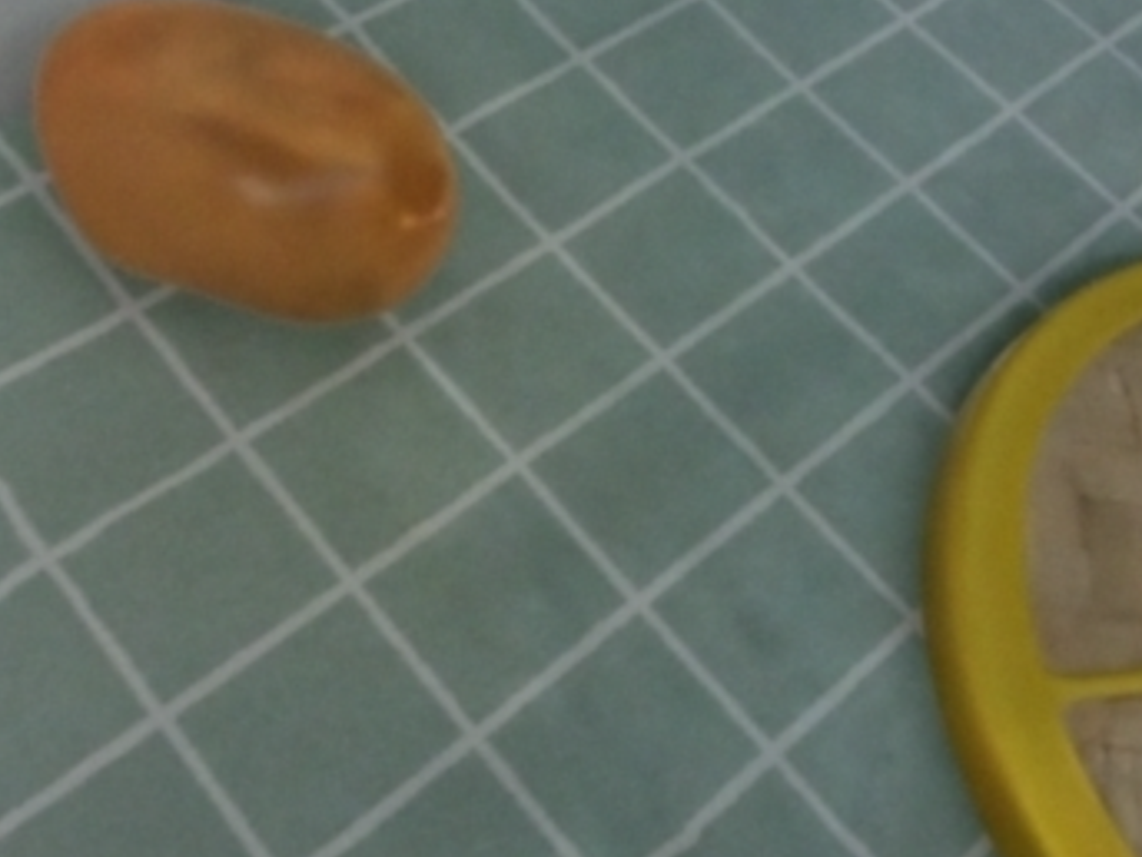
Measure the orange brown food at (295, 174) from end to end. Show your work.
Actual span ≈ 9.1 cm
Edges: (33, 87), (454, 227)
Span in pixels = sqrt((454 - 33)^2 + (227 - 87)^2) = 444 px
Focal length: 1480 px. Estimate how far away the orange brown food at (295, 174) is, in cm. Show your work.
Distance = focal length * actual span / span in pixels = 1480 * 9.1 / 444 = 30.3 cm
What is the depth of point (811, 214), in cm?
37.7
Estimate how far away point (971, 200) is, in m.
0.389
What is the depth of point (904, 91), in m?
0.406
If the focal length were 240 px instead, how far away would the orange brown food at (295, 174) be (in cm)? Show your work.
Distance = focal length * actual span / span in pixels = 240 * 9.1 / 444 = 4.9 cm
